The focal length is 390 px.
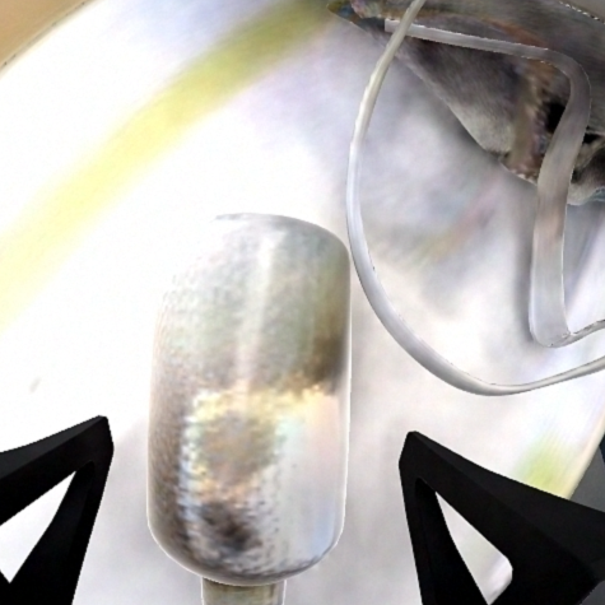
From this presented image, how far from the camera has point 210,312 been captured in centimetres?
9.1

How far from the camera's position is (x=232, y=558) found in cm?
7.9

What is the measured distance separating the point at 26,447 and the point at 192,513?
0.138 feet

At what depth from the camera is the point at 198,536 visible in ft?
0.27

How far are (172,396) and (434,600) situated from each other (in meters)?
0.09

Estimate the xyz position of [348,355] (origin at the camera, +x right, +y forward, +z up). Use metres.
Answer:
(0.013, 0.108, -0.015)

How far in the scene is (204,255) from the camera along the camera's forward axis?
0.10m

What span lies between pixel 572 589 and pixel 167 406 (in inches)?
3.68

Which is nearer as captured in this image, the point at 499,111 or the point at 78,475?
the point at 78,475

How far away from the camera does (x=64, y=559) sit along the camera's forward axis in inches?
2.80

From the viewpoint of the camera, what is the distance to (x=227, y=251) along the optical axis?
0.308ft

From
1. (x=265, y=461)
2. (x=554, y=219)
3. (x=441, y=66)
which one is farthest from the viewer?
(x=441, y=66)

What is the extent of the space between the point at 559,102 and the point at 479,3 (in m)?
0.06

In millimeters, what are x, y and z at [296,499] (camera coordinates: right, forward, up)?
(-1, 86, -47)

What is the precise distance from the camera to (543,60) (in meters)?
0.11

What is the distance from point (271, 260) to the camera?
0.09 meters

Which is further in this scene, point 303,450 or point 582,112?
point 582,112

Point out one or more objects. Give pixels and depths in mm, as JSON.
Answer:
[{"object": "glue bottle", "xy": [265, 479], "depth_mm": 84}]
